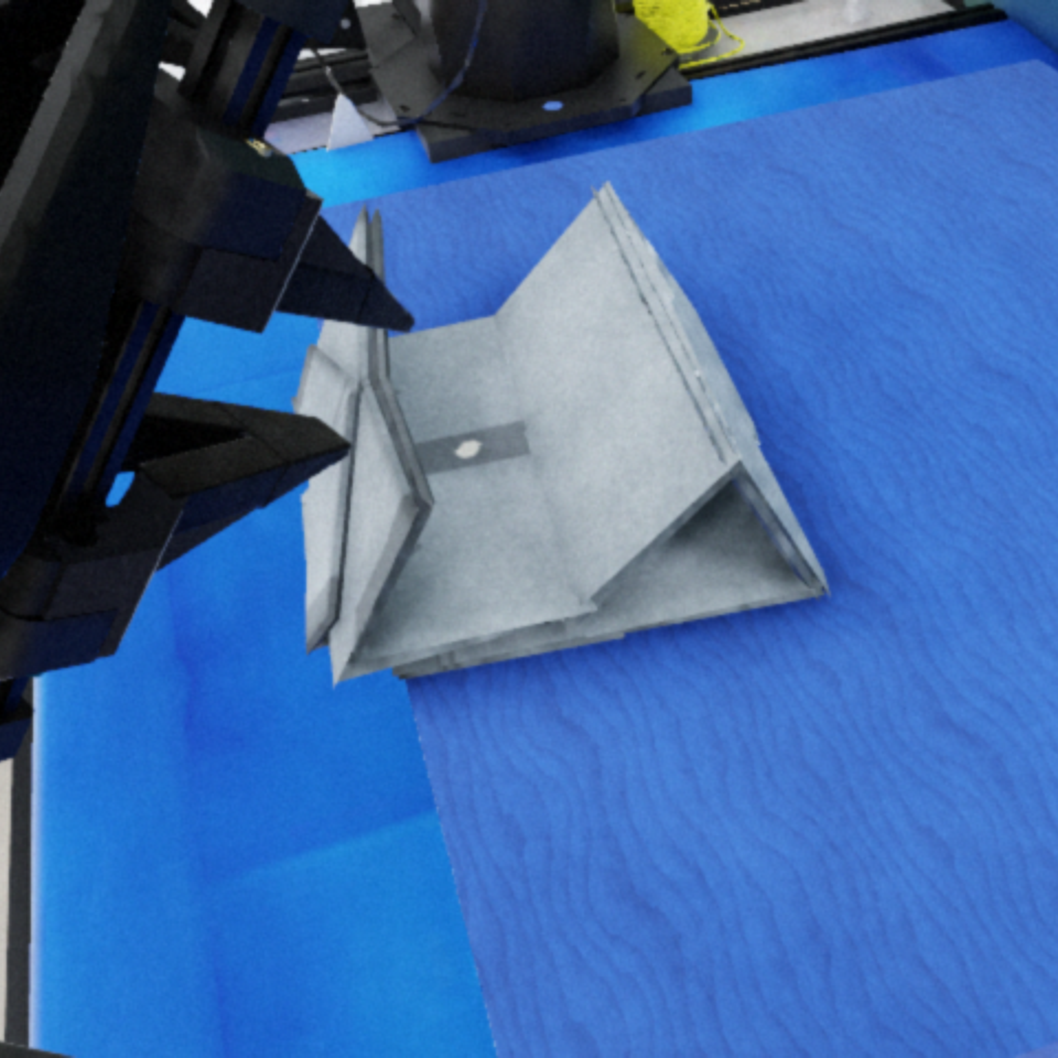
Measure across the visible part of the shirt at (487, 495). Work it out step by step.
Real size ~ 15.8 cm
Endpoints: (306, 580), (731, 381)
Size in pixels = sqrt((731 - 306)**2 + (580 - 381)**2) = 469 px
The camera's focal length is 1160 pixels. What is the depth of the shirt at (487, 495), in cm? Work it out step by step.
Distance = focal length * real size / size in pixels = 1160 * 15.8 / 469 = 39.1 cm
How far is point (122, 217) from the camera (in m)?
0.152
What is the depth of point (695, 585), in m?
0.378
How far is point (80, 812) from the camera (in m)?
0.428
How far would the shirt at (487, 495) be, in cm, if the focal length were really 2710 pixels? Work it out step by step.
Distance = focal length * real size / size in pixels = 2710 * 15.8 / 469 = 91.3 cm
